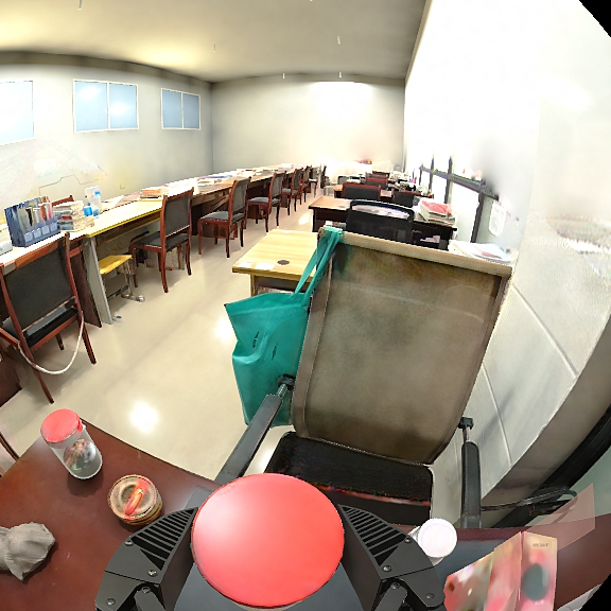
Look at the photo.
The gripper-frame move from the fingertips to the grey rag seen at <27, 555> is 333 millimetres left, 222 millimetres down and 111 millimetres forward.
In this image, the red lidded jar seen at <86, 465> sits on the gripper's left.
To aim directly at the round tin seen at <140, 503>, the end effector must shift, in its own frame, down.
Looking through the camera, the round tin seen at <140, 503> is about 346 millimetres away.
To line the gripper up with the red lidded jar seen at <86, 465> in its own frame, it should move 285 millimetres left and 112 millimetres down.
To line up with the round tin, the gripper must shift left.
